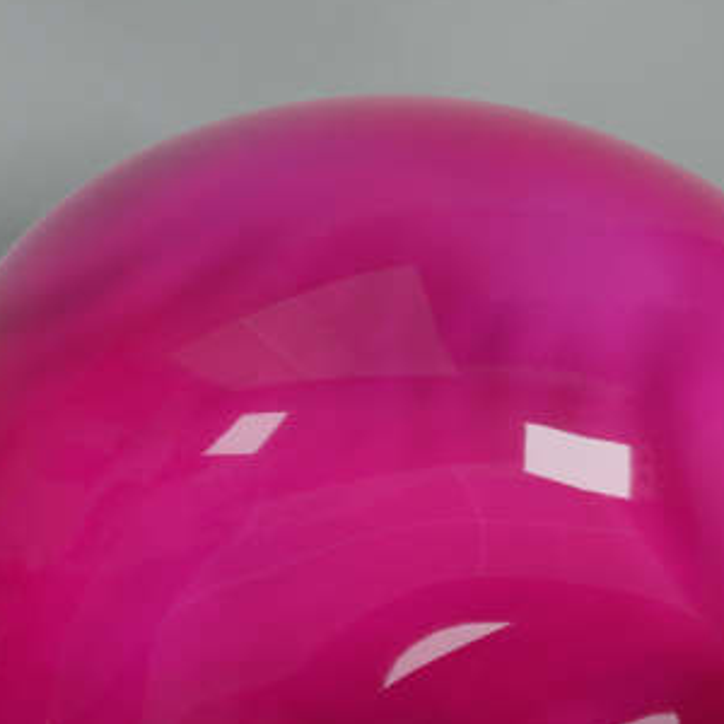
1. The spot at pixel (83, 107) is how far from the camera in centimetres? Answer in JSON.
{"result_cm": 20.8}
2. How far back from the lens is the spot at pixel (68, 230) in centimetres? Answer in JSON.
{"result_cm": 11.7}
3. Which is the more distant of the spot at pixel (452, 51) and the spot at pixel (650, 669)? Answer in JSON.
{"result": "spot at pixel (452, 51)"}
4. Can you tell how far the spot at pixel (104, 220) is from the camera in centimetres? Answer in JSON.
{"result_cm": 11.5}
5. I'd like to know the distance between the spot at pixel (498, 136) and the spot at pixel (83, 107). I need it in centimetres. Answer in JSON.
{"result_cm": 10.4}
